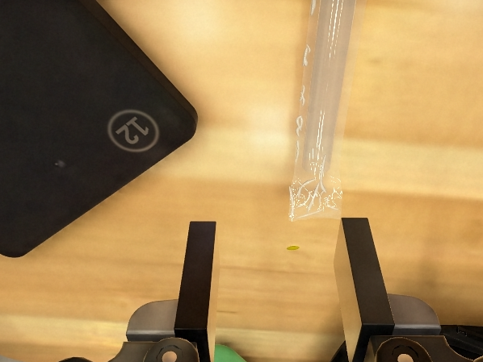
The distance separating the clear plastic tube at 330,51 from the fingertips is 6.8 cm.
The gripper's remaining advance to be level with the surface at 295,359 is 5.5 cm.
To be in line with the surface at 402,210, the fingertips should slide 6.1 cm to the right.
